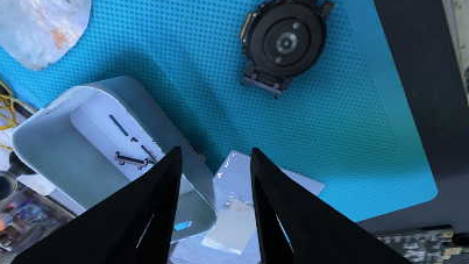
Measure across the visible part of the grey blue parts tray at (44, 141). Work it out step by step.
Physical size ≈ 9.1 cm
Edges: (79, 205), (176, 128)
Size in the image = √((176 − 79)² + (205 − 128)²) = 124 px
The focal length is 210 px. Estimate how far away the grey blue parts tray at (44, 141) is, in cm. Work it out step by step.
Depth = focal length × physical size / size in the image = 210 × 9.1 / 124 = 15.4 cm
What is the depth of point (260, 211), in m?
0.097
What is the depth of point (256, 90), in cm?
14.7
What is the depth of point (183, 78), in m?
0.146
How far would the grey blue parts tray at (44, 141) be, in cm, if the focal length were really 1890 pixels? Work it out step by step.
Depth = focal length × physical size / size in the image = 1890 × 9.1 / 124 = 138.7 cm
